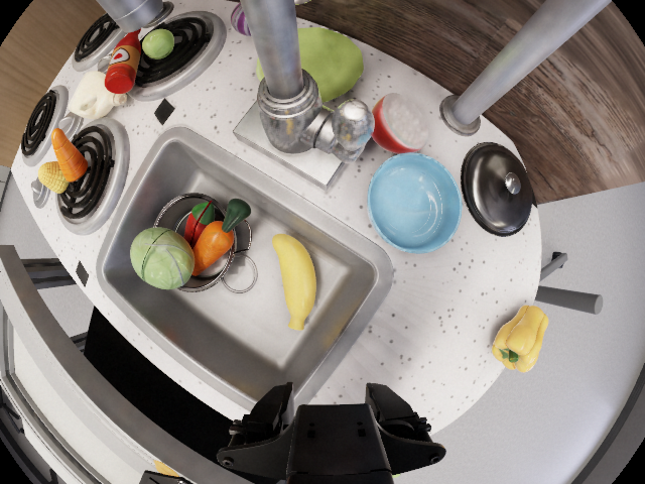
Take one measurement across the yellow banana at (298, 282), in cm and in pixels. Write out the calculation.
True size ≈ 8.3 cm
Edges: (289, 235), (305, 318)
Size in the image = √((305 − 289)² + (318 − 235)²) = 85 px
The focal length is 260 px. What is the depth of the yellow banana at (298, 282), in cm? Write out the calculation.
Depth = focal length × true size ÷ size in the image = 260 × 8.3 ÷ 85 = 25.4 cm
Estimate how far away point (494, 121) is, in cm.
20.6
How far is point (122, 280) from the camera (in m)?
0.220
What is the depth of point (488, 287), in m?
0.206
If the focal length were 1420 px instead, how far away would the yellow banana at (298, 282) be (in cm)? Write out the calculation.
Depth = focal length × true size ÷ size in the image = 1420 × 8.3 ÷ 85 = 138.7 cm
